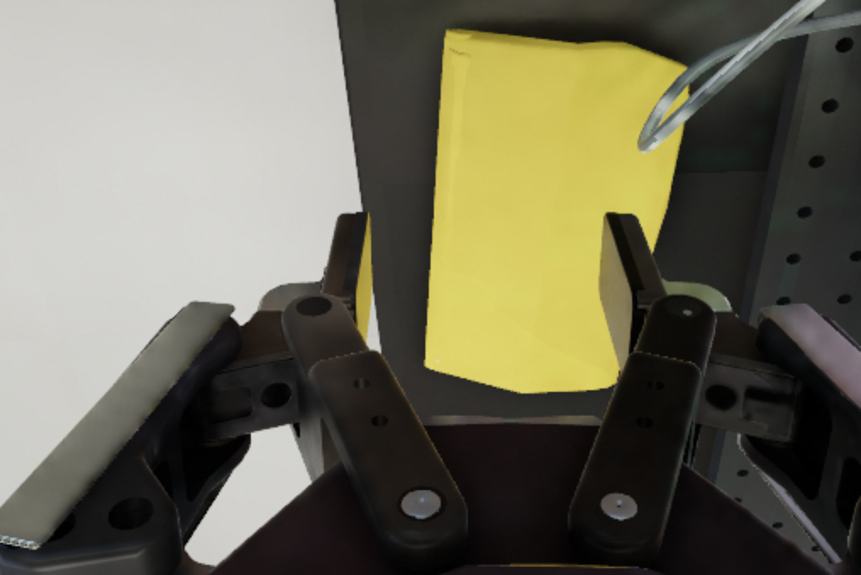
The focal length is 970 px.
> how far left-right is pixel (746, 256) relative to the hand
Right: 118 millimetres
> Robot, is pixel (631, 145) under 400 millimetres from your finger tips?
Yep
> Report the distance pixel (746, 256) lies ahead of the fingertips along the gripper's heading.
161 millimetres
> Looking at the wrist feed, should the fingers be moved up or down to point at pixel (746, 256)?
Down
